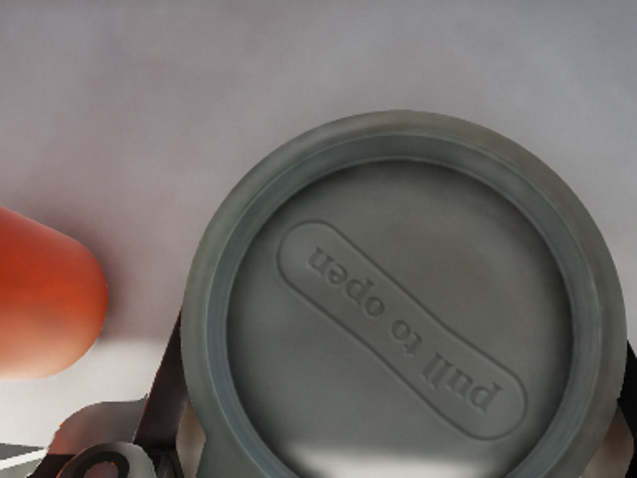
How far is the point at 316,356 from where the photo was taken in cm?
10.9

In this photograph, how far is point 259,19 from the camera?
0.559 ft

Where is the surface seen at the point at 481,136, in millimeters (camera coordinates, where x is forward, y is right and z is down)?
(102, 25, -16)

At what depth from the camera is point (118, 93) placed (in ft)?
0.553

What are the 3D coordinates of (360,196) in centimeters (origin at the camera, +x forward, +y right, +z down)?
(11.4, 0.7, -0.7)

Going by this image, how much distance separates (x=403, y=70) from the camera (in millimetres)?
166

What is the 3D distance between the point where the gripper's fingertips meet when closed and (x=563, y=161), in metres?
0.063

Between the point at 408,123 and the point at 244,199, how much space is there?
0.028m

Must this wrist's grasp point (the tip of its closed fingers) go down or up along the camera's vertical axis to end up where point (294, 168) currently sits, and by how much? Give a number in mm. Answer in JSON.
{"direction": "up", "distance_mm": 24}

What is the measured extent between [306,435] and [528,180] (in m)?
0.054

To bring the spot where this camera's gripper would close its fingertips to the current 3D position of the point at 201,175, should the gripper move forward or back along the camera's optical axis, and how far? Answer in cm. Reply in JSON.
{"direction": "forward", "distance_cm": 3.4}

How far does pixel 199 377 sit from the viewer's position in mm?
97

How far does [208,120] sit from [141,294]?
45 mm

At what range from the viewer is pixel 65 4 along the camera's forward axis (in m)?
0.174

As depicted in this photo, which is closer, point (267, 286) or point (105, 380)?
point (267, 286)

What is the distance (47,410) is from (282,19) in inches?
4.33

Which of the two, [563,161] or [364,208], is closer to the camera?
[364,208]

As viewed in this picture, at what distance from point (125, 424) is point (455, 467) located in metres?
0.051

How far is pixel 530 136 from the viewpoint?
0.161m

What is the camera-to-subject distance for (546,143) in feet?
0.525

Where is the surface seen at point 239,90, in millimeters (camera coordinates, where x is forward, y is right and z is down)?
(167, -20, -37)

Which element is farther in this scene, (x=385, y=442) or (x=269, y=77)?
(x=269, y=77)

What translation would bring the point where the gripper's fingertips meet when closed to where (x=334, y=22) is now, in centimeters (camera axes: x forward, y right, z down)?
(4.0, -1.1, -6.8)

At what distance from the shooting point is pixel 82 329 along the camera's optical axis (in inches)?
5.77

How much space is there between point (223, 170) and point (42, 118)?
4.7cm
